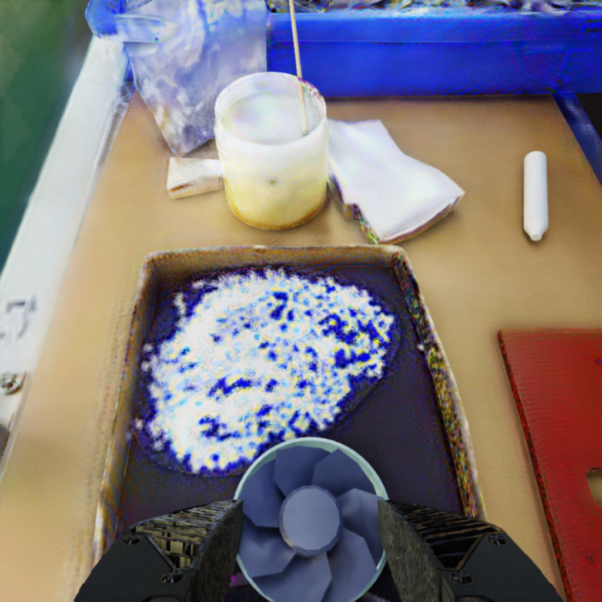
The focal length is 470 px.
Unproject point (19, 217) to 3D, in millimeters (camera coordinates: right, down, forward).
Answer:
(-209, -62, 349)

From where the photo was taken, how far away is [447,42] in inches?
14.28

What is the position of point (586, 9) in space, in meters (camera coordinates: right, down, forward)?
(0.216, -0.220, 0.355)

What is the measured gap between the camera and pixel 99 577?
4.25 inches

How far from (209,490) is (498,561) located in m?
0.137

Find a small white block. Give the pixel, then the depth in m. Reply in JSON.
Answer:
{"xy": [187, 176], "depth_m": 0.339}

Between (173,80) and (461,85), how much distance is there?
23.8 centimetres

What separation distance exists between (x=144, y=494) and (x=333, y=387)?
0.333ft

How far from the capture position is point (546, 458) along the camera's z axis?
0.764 feet

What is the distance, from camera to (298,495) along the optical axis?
0.577ft

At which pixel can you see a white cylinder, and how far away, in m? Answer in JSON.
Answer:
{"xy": [531, 226], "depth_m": 0.310}

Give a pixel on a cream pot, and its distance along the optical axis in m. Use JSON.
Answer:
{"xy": [284, 179], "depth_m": 0.287}

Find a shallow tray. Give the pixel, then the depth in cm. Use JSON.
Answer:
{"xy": [432, 463], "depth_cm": 22.1}

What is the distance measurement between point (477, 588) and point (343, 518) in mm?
80

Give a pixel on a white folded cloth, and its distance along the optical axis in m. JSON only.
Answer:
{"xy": [393, 177], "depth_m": 0.319}

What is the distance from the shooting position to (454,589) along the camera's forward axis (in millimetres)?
103

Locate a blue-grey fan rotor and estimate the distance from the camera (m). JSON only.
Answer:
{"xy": [292, 490], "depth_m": 0.181}

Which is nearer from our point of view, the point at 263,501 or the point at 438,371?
the point at 263,501

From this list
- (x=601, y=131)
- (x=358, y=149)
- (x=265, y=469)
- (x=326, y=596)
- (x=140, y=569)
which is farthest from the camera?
(x=601, y=131)

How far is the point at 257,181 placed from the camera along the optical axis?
11.35 inches

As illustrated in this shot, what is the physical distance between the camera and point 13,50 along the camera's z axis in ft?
1.560

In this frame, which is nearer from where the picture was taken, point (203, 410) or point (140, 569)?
point (140, 569)

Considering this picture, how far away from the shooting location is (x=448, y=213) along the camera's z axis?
12.98 inches
